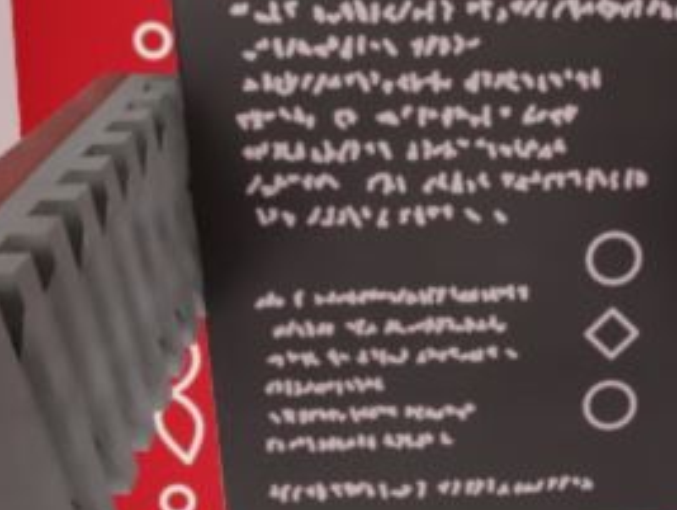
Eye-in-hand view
The estimated depth of the spot at pixel x=348, y=158 from the camera is 7.0 cm.
The z-distance from the camera to the spot at pixel x=632, y=440 is 7.4 cm.
In camera coordinates, the spot at pixel x=305, y=29 has a depth of 6.8 cm.
